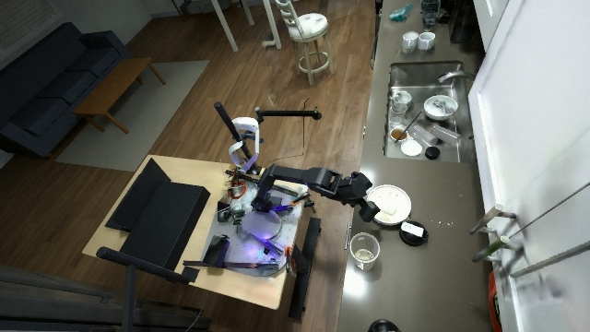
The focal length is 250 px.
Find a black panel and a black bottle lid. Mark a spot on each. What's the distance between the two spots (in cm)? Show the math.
Black panel: at (146, 184), depth ≈ 135.7 cm
Black bottle lid: at (412, 229), depth ≈ 92.7 cm
Offset across the image ≈ 125.5 cm
Depth offset = 135.7 − 92.7 = 43.0 cm
Straight-line distance = √(offset across the image² + depth offset²) = √(125.5² + 43.0²) = 132.7 cm
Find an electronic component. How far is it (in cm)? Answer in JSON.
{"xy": [229, 217], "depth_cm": 128.7}
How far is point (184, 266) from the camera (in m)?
1.233
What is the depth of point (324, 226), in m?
2.025
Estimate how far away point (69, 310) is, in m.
0.903
